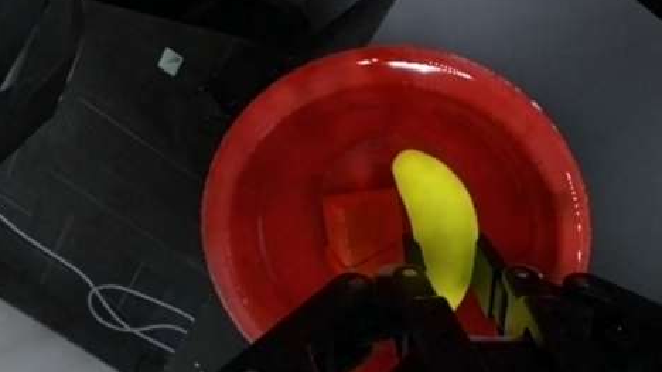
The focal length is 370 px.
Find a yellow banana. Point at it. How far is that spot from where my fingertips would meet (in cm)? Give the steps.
Where the fingertips would meet: at (443, 253), depth ≈ 17.3 cm
Yellow banana: at (440, 238), depth ≈ 15.0 cm
Forward = object depth - fingertip depth = 15.0 - 17.3 = -2.3 cm
Right of the fingertips ≈ -0.4 cm
Down from the fingertips ≈ -0.9 cm
Distance = √(forward² + right² + down²) = √((-2.3)² + (-0.4)² + (-0.9)²) = 2.5 cm
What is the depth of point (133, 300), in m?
1.18
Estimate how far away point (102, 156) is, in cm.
104.5
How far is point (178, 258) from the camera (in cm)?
111.3
